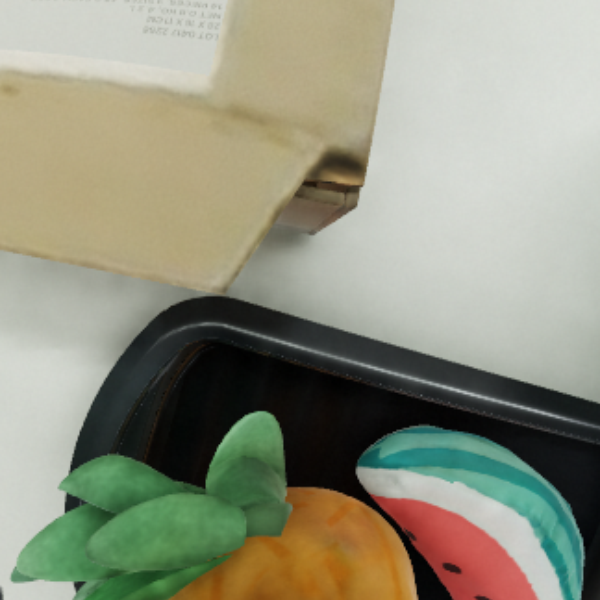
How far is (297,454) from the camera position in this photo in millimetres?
209

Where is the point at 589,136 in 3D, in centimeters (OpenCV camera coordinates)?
(12.6, -6.8, 20.7)

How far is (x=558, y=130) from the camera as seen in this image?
0.678 ft

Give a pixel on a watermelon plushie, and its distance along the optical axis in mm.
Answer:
(532, 582), 168 mm

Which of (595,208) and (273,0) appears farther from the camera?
(595,208)

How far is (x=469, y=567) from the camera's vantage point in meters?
0.170

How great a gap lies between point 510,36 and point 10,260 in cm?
22.9

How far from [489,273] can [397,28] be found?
0.104 meters

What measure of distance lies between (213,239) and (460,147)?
0.476 feet

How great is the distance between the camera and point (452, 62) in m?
0.203

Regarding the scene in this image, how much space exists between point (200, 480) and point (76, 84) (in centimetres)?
16.4

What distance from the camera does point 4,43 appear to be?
0.280 feet

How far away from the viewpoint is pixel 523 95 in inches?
8.08

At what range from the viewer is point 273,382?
20.7 centimetres

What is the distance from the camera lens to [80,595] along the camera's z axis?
0.481 feet

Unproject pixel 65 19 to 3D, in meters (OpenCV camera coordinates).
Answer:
(-0.043, -0.053, 0.087)

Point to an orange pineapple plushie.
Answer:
(249,547)

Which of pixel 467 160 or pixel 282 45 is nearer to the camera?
pixel 282 45
